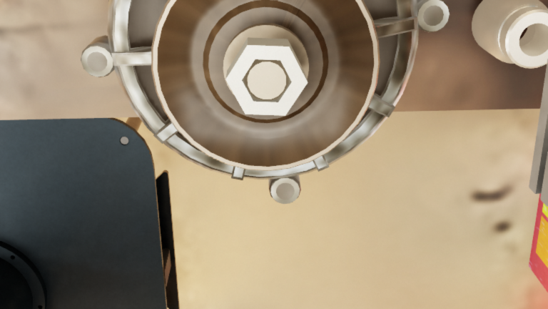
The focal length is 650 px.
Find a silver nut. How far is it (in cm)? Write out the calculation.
Pixel: (277, 51)
Edge pixels: (226, 74), (306, 78)
Span in the image = sqrt((306 - 226)**2 + (78 - 74)**2) = 80 px
Physical span ~ 2.4 cm
Distance from the camera = focal length * physical span / span in the image = 650 * 2.4 / 80 = 19.5 cm
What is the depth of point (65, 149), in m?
0.868
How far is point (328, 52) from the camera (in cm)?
21.8
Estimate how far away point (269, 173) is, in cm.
27.1
